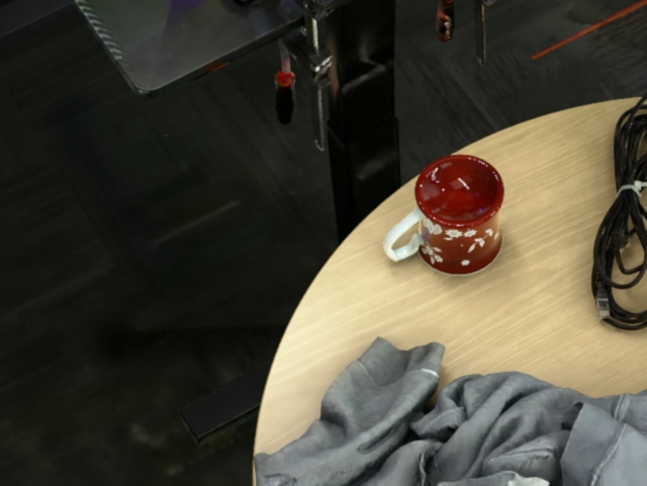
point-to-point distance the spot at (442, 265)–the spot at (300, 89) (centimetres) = 114
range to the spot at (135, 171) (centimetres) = 313
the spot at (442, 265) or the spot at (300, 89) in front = spot at (442, 265)
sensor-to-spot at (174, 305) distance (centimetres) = 299
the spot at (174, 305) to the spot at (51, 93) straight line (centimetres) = 46
